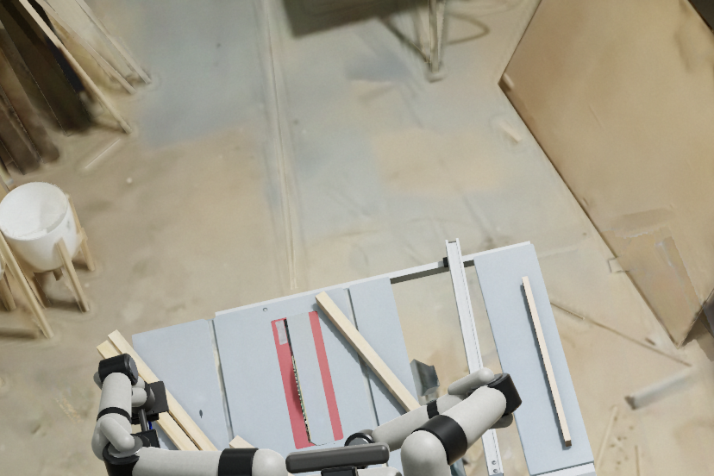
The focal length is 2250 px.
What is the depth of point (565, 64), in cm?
594.6
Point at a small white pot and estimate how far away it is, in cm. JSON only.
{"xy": [47, 232], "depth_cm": 585.7}
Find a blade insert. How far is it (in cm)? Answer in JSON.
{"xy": [315, 392], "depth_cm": 466.3}
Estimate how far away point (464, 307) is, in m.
4.679
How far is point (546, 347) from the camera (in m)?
4.632
